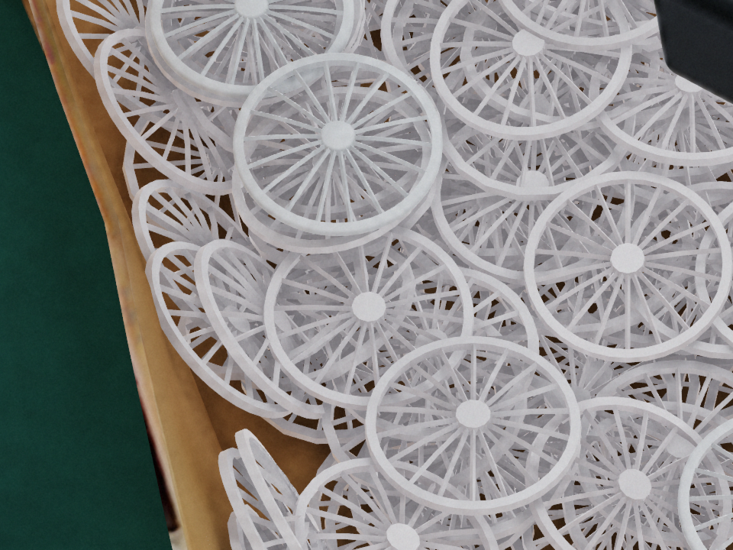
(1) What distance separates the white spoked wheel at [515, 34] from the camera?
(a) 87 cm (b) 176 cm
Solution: (a) 87 cm
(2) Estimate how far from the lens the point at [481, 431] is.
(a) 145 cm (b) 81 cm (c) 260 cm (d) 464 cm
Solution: (b) 81 cm
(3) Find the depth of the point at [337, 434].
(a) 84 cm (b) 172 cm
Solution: (a) 84 cm
